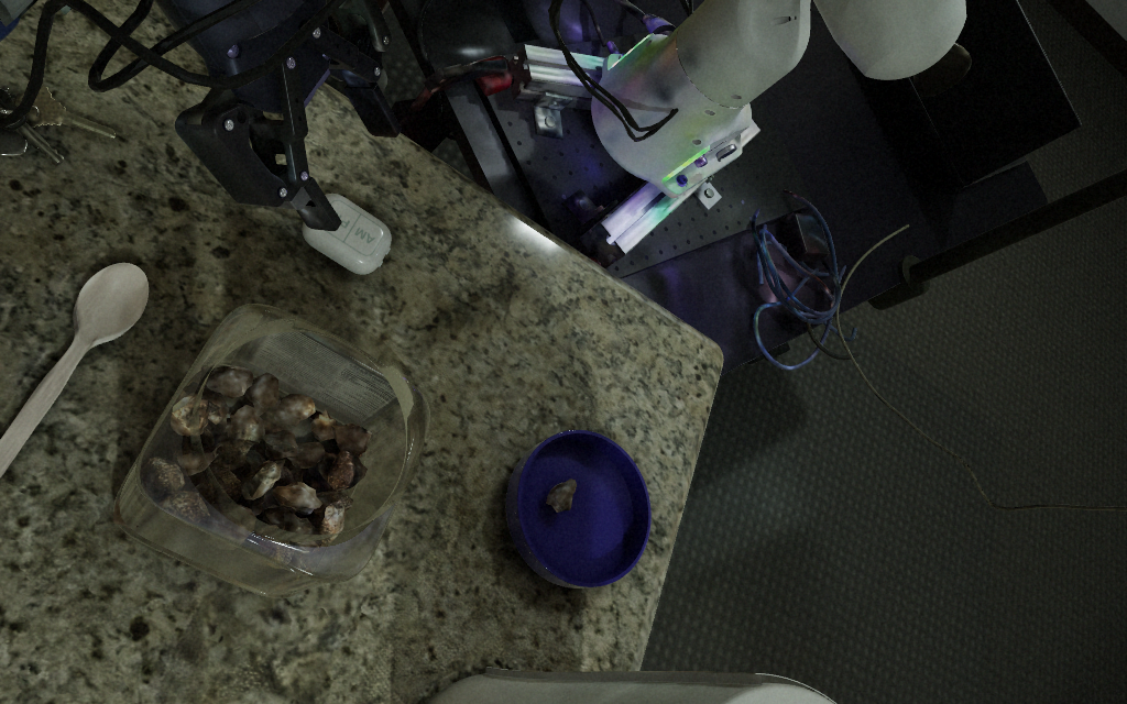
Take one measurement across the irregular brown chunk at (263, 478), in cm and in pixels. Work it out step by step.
Real size ≈ 2.9 cm
Edges: (242, 494), (283, 464)
Size in the image = √((283 − 242)² + (494 − 464)²) = 51 px
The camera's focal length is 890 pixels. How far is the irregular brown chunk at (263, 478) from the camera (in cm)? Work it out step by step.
Depth = focal length × real size ÷ size in the image = 890 × 2.9 ÷ 51 = 50.6 cm
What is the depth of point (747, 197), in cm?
121.2
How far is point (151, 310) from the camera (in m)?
0.562
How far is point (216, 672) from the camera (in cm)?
52.0
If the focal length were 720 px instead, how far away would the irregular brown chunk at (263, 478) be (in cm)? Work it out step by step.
Depth = focal length × real size ÷ size in the image = 720 × 2.9 ÷ 51 = 40.9 cm
